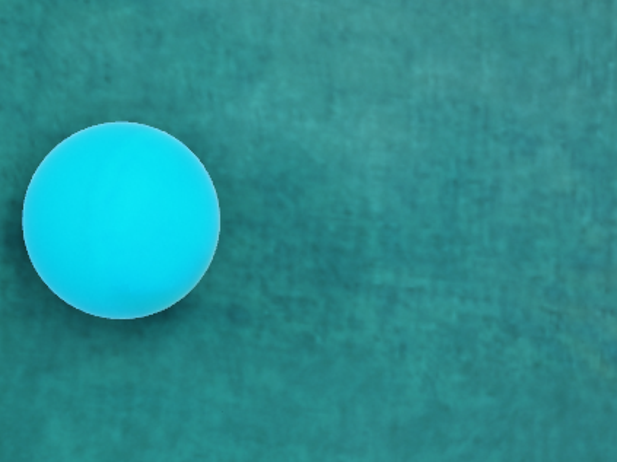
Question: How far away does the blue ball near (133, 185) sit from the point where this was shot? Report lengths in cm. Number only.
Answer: 72.2

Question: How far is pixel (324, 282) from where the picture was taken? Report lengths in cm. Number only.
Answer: 78.3

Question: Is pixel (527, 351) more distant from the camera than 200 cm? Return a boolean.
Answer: false

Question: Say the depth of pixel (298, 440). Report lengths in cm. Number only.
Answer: 77.6

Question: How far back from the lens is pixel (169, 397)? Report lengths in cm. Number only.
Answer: 77.5

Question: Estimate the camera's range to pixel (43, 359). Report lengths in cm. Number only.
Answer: 77.5

